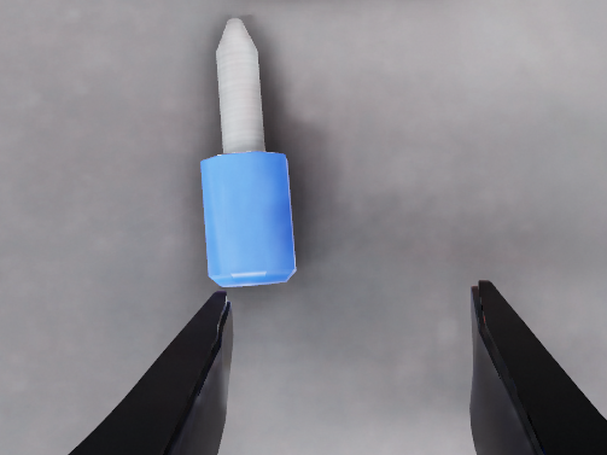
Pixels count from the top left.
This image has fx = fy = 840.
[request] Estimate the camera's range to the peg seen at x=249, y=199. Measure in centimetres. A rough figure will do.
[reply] 15 cm.
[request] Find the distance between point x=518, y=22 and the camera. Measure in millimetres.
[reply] 167 mm.
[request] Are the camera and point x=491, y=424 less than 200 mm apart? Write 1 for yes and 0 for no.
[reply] 1
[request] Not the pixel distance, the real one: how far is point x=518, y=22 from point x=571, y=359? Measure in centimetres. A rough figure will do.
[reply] 7 cm.
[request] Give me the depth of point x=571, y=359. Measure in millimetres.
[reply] 172 mm.
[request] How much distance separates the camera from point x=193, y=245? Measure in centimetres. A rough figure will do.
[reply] 17 cm.
